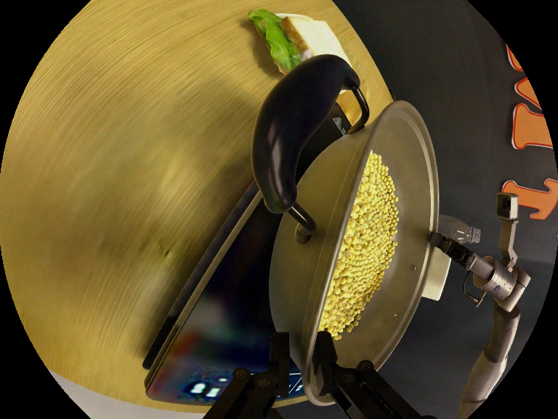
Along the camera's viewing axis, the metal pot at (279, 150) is 4.9cm out.
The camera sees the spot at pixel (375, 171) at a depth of 21.0cm.
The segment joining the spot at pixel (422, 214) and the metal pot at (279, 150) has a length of 27.5cm.
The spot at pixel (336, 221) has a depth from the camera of 6.8cm.
